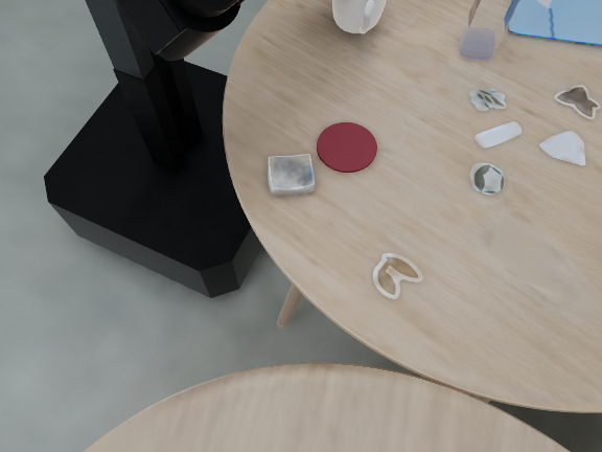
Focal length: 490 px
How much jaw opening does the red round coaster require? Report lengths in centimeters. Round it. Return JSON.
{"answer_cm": 9}
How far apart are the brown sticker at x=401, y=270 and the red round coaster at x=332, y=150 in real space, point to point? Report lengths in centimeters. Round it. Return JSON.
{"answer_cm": 21}
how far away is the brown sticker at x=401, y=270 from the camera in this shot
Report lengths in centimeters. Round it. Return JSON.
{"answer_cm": 64}
